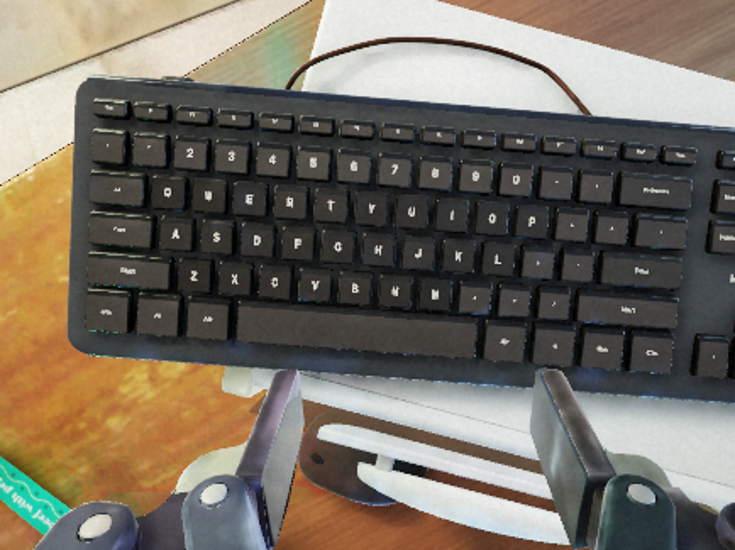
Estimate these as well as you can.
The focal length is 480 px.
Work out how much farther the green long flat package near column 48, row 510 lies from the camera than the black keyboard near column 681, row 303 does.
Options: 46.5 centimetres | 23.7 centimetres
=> 23.7 centimetres
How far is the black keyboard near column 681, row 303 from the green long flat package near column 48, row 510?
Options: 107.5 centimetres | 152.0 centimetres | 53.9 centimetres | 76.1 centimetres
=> 53.9 centimetres
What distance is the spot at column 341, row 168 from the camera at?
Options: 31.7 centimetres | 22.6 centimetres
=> 22.6 centimetres
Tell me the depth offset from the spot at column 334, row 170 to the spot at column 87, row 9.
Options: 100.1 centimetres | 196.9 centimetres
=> 100.1 centimetres
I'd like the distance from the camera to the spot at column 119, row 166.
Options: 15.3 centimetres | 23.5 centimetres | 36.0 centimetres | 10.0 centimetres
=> 23.5 centimetres
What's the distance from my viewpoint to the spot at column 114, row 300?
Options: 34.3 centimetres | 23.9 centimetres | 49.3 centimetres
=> 23.9 centimetres
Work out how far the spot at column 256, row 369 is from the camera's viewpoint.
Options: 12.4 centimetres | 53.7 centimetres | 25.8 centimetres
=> 25.8 centimetres
